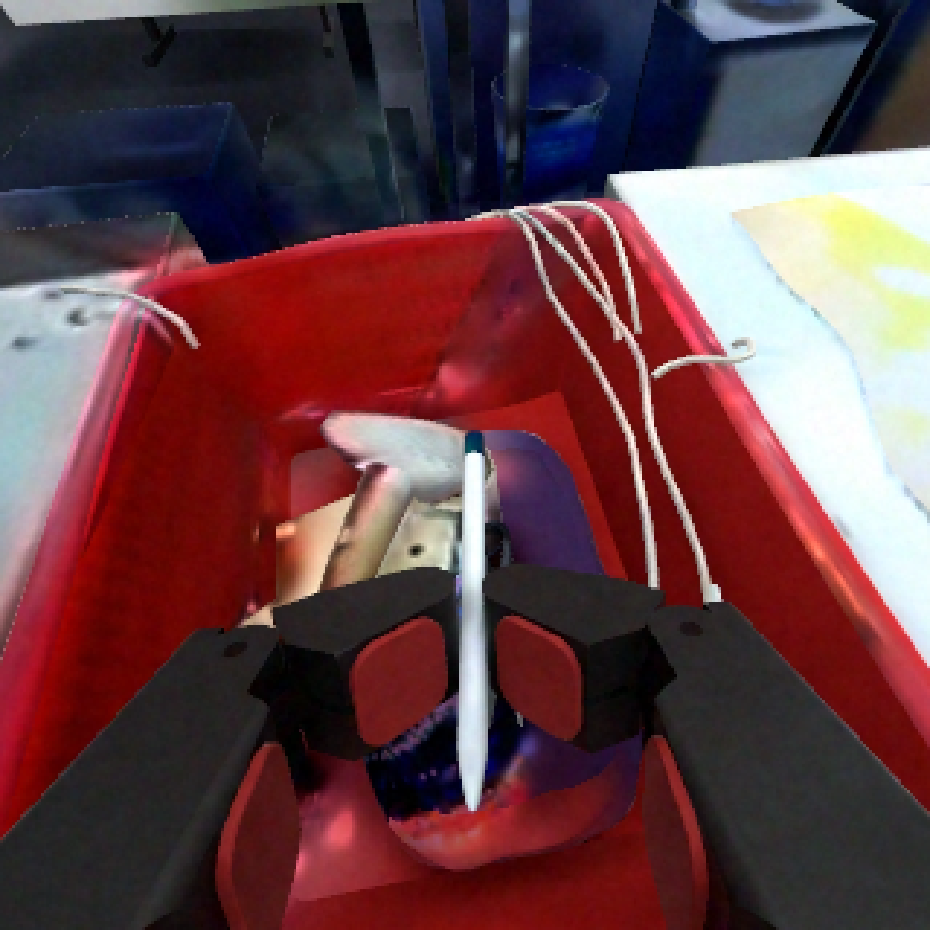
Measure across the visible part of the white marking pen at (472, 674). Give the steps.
Actual size: about 13.7 cm
Opposite edges: (472, 430), (472, 810)
Size in pixels = 810 - 430 = 380 px
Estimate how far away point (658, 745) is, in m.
0.09
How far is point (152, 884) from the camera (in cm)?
6.8
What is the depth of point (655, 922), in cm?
16.8
